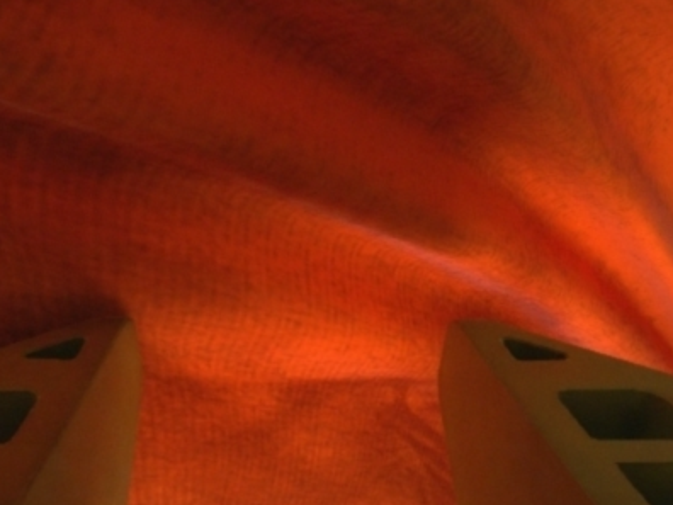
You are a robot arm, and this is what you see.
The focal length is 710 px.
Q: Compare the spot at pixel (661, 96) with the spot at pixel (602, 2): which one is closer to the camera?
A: spot at pixel (602, 2)
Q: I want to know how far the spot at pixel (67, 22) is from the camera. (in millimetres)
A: 61
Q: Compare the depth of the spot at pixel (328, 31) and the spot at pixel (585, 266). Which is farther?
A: spot at pixel (585, 266)
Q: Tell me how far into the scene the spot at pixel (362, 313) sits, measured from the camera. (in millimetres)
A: 117
